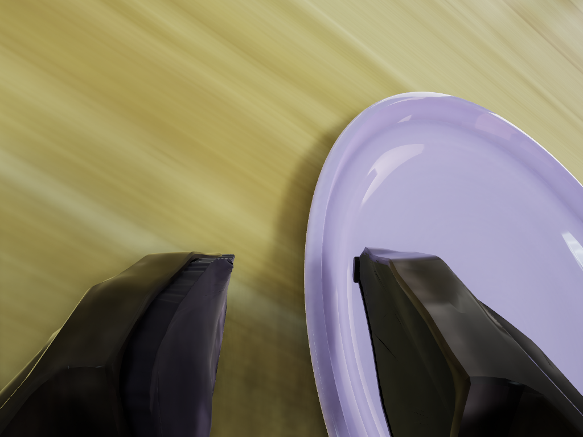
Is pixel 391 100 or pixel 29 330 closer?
pixel 29 330

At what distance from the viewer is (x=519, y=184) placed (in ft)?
0.598

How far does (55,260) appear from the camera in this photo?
83mm

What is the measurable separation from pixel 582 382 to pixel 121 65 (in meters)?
0.206

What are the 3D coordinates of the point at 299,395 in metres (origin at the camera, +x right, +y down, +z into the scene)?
(0.002, 0.046, 0.096)

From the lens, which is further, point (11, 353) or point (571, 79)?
point (571, 79)

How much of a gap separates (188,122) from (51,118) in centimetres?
3.6

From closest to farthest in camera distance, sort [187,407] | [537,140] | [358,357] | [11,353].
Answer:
[187,407]
[11,353]
[358,357]
[537,140]

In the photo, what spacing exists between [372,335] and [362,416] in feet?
0.099

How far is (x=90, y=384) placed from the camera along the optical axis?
33 mm

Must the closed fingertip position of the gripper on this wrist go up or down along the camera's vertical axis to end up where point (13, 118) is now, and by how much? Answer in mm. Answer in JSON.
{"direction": "up", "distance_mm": 35}

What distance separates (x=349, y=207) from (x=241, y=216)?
0.113 ft

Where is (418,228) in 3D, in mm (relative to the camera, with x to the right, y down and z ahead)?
(48, 4, 140)

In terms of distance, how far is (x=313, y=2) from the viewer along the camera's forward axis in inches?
7.13

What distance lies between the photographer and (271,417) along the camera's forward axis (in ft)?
0.296

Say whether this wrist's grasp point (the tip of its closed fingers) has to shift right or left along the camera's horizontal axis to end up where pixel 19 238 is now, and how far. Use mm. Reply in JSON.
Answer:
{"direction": "left", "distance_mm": 62}

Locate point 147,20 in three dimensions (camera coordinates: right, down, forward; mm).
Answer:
(-49, -67, 125)

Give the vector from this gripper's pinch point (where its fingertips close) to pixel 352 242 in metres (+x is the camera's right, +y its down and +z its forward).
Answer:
(0.018, -0.003, 0.033)

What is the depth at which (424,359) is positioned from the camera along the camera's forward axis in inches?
1.71

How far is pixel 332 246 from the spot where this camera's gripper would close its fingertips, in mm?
21

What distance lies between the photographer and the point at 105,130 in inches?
3.99

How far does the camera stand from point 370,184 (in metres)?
0.133

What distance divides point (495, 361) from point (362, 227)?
9.2 cm

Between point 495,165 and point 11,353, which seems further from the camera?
point 495,165

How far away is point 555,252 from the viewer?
0.596ft

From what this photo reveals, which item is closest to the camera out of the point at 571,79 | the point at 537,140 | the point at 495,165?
the point at 495,165

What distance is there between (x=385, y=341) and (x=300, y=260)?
0.052 m
